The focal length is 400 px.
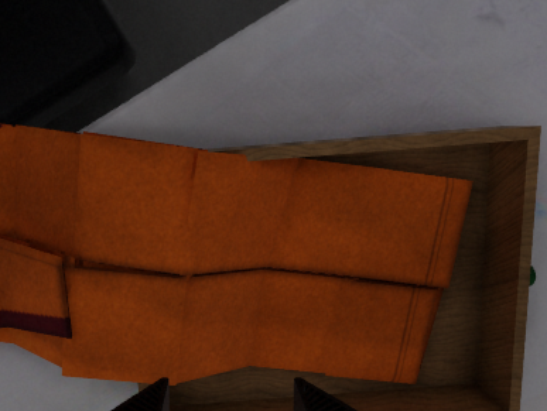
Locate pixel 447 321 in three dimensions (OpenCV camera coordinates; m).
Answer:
(0.134, 0.091, 0.339)

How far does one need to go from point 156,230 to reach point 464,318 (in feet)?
0.831

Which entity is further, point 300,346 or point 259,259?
point 300,346

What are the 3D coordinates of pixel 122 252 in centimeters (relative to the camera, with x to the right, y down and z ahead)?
(-9.8, 3.0, 24.3)

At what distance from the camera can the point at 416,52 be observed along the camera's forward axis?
11.75 inches

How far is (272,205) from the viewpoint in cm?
27.7

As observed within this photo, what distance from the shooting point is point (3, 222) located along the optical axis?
26.1 cm

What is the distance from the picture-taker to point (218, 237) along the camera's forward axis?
0.258m

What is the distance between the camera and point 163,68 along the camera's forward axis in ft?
3.165

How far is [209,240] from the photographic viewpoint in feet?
0.834

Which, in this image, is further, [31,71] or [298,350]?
[31,71]

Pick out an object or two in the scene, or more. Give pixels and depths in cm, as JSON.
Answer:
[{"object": "shirt", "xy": [221, 228], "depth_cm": 25.7}]

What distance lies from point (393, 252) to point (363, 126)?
95 millimetres

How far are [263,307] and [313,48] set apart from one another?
0.191m

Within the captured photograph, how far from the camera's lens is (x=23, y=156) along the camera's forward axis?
0.836ft

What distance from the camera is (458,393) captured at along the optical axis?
34.1cm

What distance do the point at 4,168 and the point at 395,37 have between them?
292 millimetres
